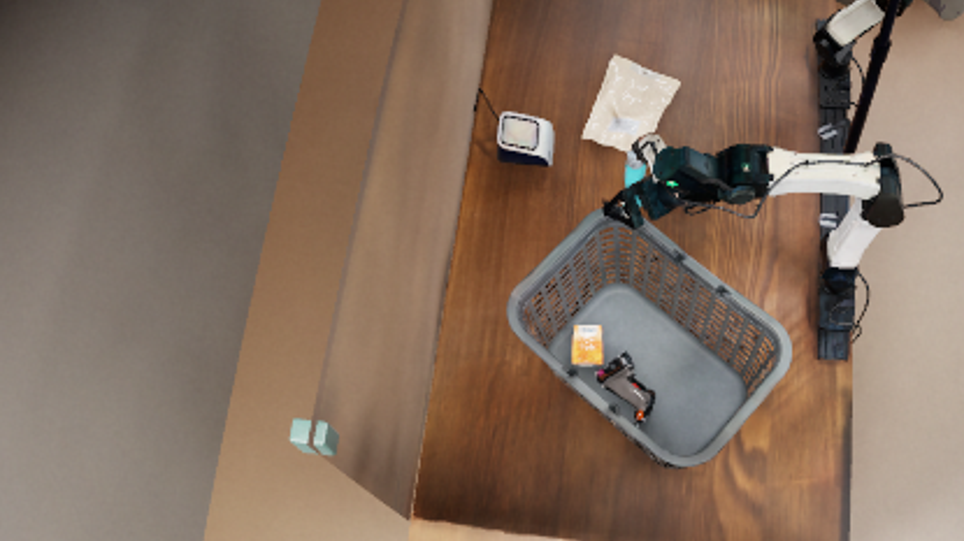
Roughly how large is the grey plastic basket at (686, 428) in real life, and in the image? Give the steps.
Real size ≈ 43.7 cm
Edge pixels: (552, 251), (747, 418)
Size in pixels = √((747 − 552)² + (418 − 251)²) = 257 px
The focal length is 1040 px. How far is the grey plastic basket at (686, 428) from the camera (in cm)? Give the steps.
Depth = focal length × real size ÷ size in pixels = 1040 × 43.7 ÷ 257 = 176.8 cm
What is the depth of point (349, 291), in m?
1.300
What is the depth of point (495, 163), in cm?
219.3
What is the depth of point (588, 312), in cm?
199.1
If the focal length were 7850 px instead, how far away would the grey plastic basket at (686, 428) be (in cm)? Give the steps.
Depth = focal length × real size ÷ size in pixels = 7850 × 43.7 ÷ 257 = 1334.8 cm
